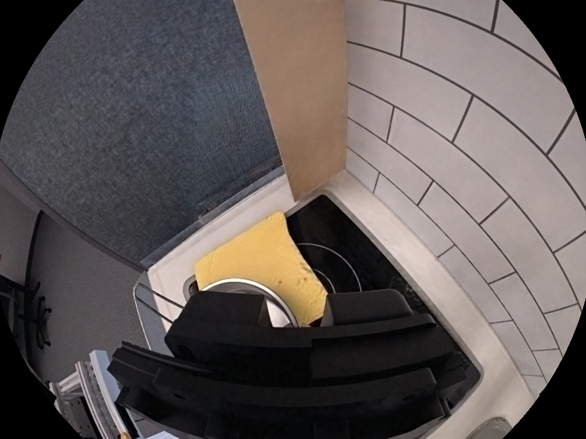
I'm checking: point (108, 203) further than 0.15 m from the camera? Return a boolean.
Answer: true
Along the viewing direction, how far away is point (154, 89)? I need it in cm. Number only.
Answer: 19.8
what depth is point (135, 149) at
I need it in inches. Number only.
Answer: 9.3
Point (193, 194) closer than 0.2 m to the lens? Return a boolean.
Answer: false
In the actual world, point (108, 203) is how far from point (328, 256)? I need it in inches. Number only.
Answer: 13.9
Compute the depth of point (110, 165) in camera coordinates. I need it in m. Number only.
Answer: 0.221
